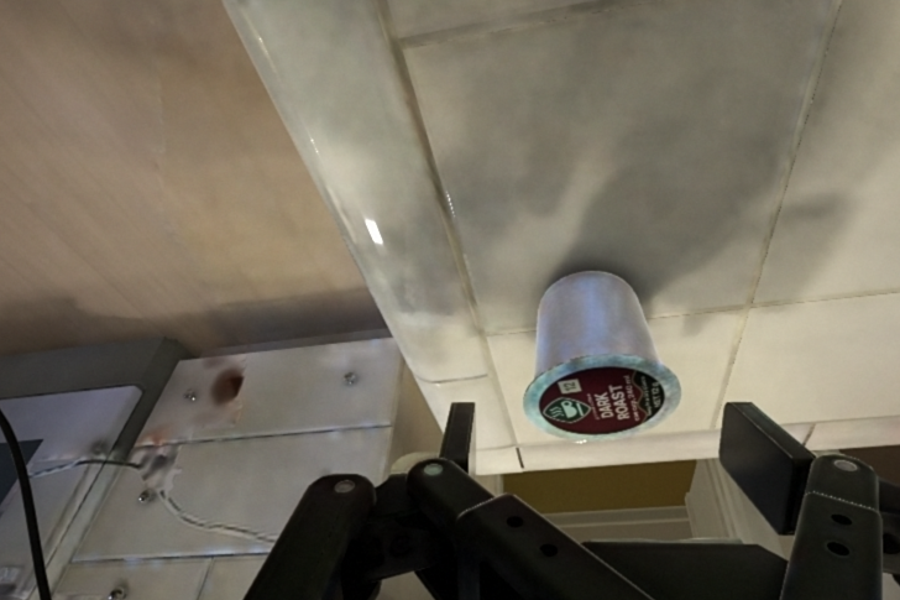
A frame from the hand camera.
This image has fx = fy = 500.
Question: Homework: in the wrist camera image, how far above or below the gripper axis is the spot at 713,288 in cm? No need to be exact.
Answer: up 4 cm

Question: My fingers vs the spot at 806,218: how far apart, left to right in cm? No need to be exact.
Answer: right 7 cm

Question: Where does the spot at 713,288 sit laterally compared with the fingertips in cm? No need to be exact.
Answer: right 5 cm

